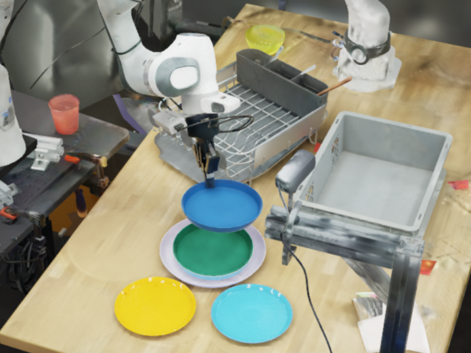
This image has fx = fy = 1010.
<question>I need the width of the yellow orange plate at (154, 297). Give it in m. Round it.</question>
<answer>0.2 meters</answer>
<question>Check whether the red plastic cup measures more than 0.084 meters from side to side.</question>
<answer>no</answer>
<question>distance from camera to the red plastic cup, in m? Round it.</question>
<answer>2.6 meters</answer>
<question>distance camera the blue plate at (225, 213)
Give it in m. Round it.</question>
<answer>2.3 meters</answer>
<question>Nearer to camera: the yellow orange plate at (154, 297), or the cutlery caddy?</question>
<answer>the yellow orange plate</answer>
